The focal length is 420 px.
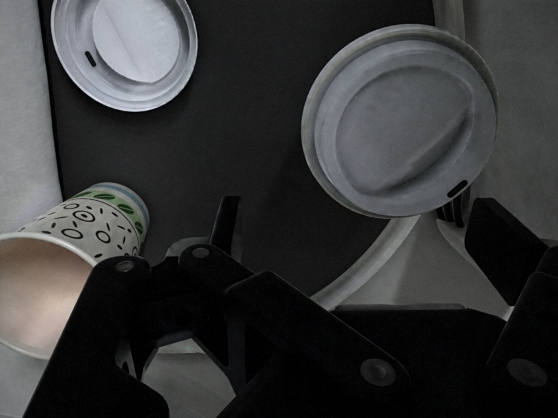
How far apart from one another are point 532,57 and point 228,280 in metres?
0.229

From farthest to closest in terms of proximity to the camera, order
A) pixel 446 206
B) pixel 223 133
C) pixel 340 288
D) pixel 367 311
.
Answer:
pixel 340 288
pixel 446 206
pixel 223 133
pixel 367 311

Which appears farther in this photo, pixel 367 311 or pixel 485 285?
pixel 485 285

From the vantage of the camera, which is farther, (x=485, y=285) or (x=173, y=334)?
(x=485, y=285)

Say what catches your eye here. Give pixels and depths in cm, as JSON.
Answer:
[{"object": "white lid", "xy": [392, 95], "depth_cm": 17.8}]

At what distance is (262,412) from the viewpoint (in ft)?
0.236

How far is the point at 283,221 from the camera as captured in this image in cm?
34.4

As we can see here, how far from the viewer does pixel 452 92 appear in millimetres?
178

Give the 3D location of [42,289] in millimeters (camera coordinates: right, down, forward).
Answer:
(-163, 56, 292)

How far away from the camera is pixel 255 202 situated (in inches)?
13.27

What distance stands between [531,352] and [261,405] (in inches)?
1.95

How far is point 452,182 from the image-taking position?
19.3cm

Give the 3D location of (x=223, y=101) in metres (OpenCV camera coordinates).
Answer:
(-0.040, -0.077, 0.303)

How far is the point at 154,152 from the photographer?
1.049ft

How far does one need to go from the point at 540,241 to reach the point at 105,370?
0.392 ft

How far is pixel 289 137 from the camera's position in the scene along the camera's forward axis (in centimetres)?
31.4

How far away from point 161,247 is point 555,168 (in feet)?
0.939

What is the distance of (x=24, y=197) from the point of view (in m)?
0.294
